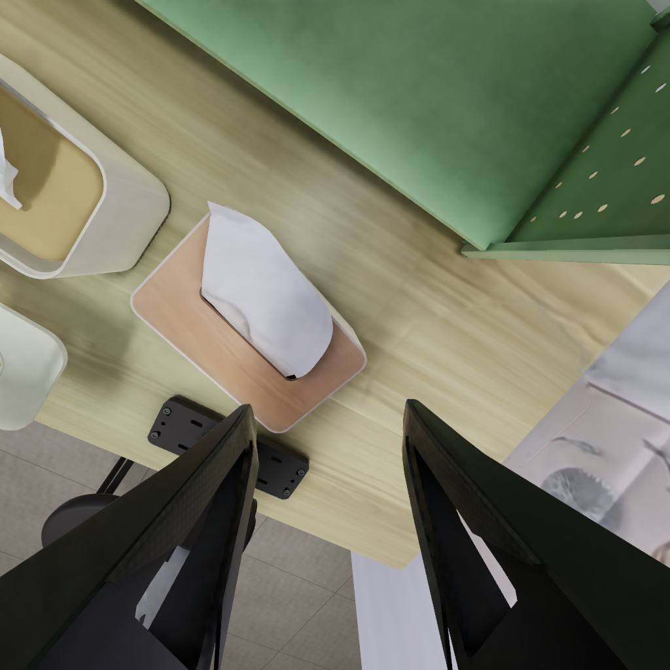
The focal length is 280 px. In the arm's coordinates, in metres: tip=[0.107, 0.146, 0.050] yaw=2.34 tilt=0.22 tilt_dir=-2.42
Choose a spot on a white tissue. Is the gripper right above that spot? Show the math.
White tissue: pixel (258, 267)
Going straight down, the gripper lands at: (325, 326)
Error right in the image ≈ -0.049 m
Error up in the image ≈ 0.046 m
Image right, in the arm's axes = (cos(yaw), sin(yaw)) = (cos(2.34), sin(2.34)) = (-0.696, 0.718)
Image up, in the arm's axes = (-sin(yaw), cos(yaw)) = (-0.718, -0.696)
Move = error right · image right + error up · image up = -0.049 · (-0.696, 0.718) + 0.046 · (-0.718, -0.696) = (0.001, -0.067) m
Goal = tip + move = (0.107, 0.146) + (0.001, -0.067) = (0.108, 0.079) m
Distance to move = √(0.001² + (-0.067)²) = 0.067 m
Lined up (within 0.02 m)? 0.067 ≥ 0.02, so no
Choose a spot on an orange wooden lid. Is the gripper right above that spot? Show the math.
Orange wooden lid: pixel (262, 387)
Going straight down, the gripper lands at: (325, 326)
Error right in the image ≈ -0.059 m
Error up in the image ≈ -0.062 m
Image right, in the arm's axes = (cos(yaw), sin(yaw)) = (cos(2.34), sin(2.34)) = (-0.696, 0.718)
Image up, in the arm's axes = (-sin(yaw), cos(yaw)) = (-0.718, -0.696)
Move = error right · image right + error up · image up = -0.059 · (-0.696, 0.718) + (-0.062) · (-0.718, -0.696) = (0.086, 0.001) m
Goal = tip + move = (0.107, 0.146) + (0.086, 0.001) = (0.193, 0.147) m
Distance to move = √(0.086² + 0.001²) = 0.086 m
Lined up (within 0.02 m)? 0.086 ≥ 0.02, so no
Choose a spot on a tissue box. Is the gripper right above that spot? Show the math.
Tissue box: pixel (142, 199)
Going straight down, the gripper lands at: (325, 326)
Error right in the image ≈ -0.155 m
Error up in the image ≈ 0.103 m
Image right, in the arm's axes = (cos(yaw), sin(yaw)) = (cos(2.34), sin(2.34)) = (-0.696, 0.718)
Image up, in the arm's axes = (-sin(yaw), cos(yaw)) = (-0.718, -0.696)
Move = error right · image right + error up · image up = -0.155 · (-0.696, 0.718) + 0.103 · (-0.718, -0.696) = (0.034, -0.183) m
Goal = tip + move = (0.107, 0.146) + (0.034, -0.183) = (0.141, -0.037) m
Distance to move = √(0.034² + (-0.183)²) = 0.186 m
Lined up (within 0.02 m)? 0.186 ≥ 0.02, so no
